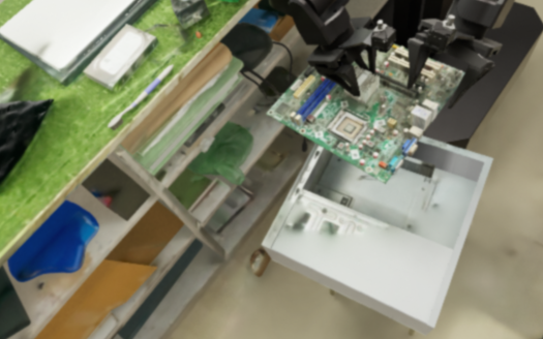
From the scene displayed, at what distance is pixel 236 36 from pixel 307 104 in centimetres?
41.0

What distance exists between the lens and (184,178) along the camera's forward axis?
1288mm

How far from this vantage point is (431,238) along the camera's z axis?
0.92 metres

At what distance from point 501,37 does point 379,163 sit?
98.0 centimetres

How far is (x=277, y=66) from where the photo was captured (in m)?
1.38

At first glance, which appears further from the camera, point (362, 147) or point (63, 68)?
point (63, 68)

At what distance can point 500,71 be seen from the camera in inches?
50.67

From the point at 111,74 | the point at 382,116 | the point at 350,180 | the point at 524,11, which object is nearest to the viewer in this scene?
the point at 382,116

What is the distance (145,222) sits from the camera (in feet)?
4.10

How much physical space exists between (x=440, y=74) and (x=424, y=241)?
0.31 m

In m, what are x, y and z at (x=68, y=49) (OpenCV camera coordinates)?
(-0.422, -0.251, 0.867)

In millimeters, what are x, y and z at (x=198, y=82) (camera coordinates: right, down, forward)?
(-162, -193, 923)

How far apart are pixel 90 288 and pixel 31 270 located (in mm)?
265

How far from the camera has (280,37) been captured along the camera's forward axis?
1.11m

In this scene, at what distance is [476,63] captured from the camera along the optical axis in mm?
555

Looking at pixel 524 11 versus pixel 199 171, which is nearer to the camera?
pixel 199 171

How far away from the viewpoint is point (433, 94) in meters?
0.70
